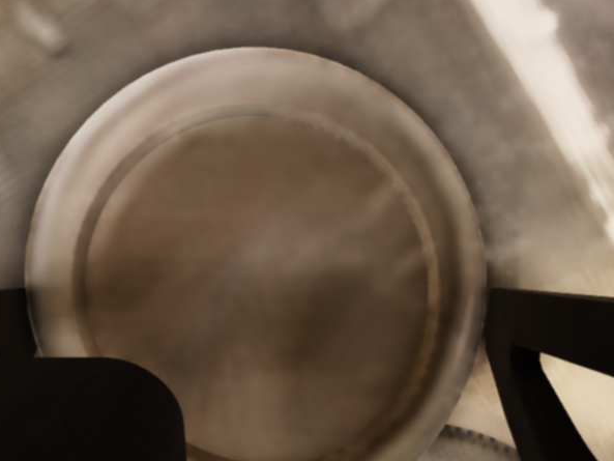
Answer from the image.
In this picture, how far from the camera is the spot at pixel 465,352? 0.13 m from the camera.
Checking: how far is the spot at pixel 497,367 from my camera right now? That's 0.12 m.
What's the depth of the spot at pixel 479,211 in this frame? Estimated at 0.13 m.
